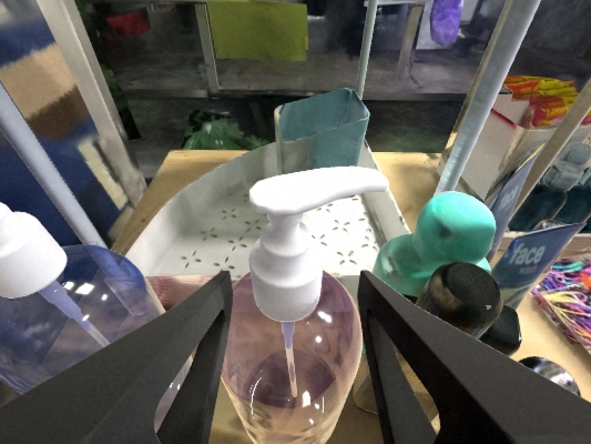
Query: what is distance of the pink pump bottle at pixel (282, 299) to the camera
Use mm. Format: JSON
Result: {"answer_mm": 102}
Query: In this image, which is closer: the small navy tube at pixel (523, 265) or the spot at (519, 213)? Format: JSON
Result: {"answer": "small navy tube at pixel (523, 265)"}
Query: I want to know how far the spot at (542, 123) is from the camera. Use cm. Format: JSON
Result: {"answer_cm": 31}
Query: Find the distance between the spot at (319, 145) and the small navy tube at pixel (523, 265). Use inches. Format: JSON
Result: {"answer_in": 8}
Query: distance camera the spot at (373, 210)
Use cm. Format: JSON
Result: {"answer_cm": 36}
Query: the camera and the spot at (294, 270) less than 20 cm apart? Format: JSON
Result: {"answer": true}
